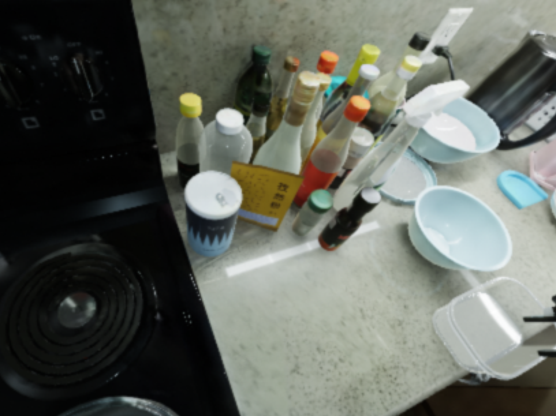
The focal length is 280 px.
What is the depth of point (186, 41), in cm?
43.8
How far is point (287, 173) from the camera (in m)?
0.42
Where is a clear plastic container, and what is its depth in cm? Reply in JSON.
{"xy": [497, 336], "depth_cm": 50.2}
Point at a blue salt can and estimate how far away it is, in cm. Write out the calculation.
Location: (204, 224)
Opposite edges: (185, 213), (237, 213)
Size in the image = 237 - 185 = 52 px
Real size ≈ 7.8 cm
Depth = focal length · real size / size in the image = 280 · 7.8 / 52 = 42.0 cm
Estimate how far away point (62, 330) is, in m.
0.41
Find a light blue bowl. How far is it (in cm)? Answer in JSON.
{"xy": [478, 229], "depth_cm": 56.6}
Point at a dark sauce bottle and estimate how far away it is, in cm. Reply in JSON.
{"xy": [343, 228], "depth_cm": 47.7}
